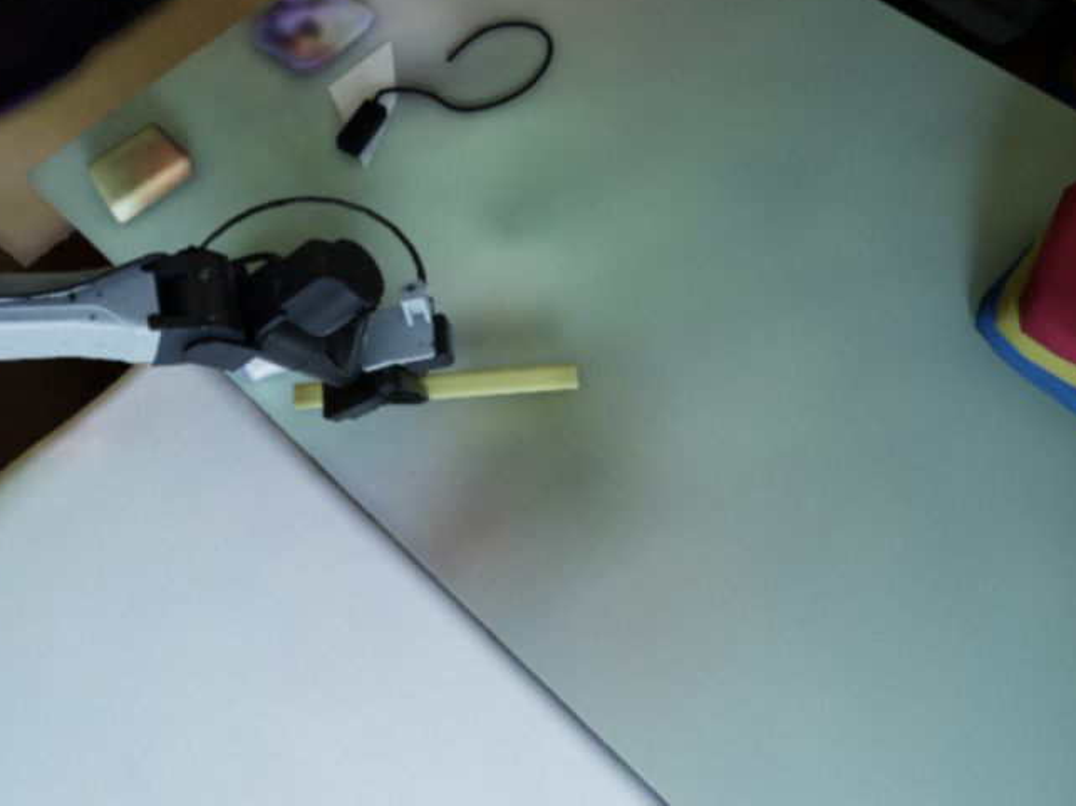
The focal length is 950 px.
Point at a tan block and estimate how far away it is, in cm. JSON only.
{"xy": [133, 175], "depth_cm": 102.6}
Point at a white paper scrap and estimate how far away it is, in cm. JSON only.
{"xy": [369, 86], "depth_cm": 113.6}
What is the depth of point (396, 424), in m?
0.934
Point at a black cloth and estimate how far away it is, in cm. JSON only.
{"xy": [42, 22], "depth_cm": 135.0}
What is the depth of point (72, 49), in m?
1.330
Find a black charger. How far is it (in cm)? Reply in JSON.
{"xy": [364, 123], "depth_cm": 108.1}
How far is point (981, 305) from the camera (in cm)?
100.0
